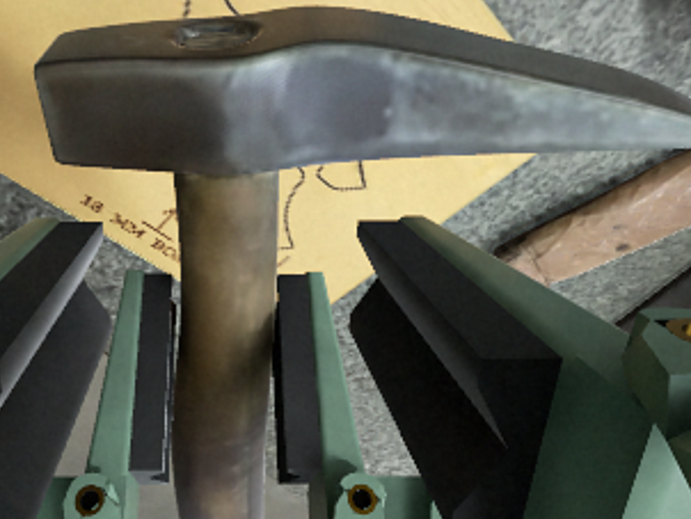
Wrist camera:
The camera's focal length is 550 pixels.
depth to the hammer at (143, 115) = 3.8 inches.
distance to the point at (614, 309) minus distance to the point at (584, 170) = 2.7 inches.
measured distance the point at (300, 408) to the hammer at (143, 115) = 2.9 inches.
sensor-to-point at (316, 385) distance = 5.1 inches.
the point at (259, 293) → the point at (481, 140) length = 2.3 inches.
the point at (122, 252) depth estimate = 10.2 inches.
